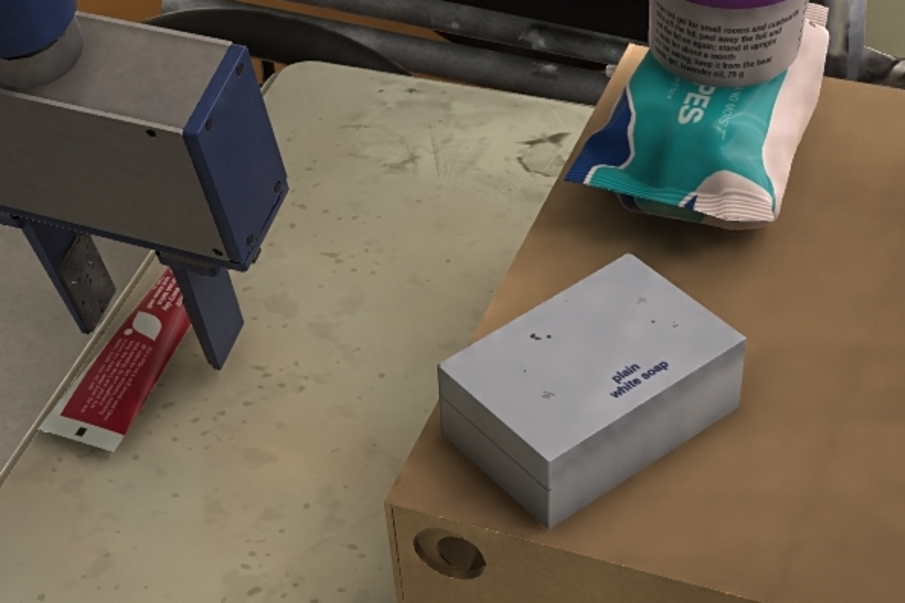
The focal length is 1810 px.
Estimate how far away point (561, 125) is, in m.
0.919
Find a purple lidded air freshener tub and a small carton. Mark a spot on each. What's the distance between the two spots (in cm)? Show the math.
Purple lidded air freshener tub: at (771, 47), depth ≈ 65.2 cm
Small carton: at (665, 357), depth ≈ 59.9 cm
Difference across the image ≈ 12.3 cm
Depth difference = 65.2 − 59.9 = 5.3 cm
Distance = √(difference across the image² + depth difference²) = √(12.3² + 5.3²) = 13.4 cm
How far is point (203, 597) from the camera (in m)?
0.723
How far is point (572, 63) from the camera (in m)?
1.759
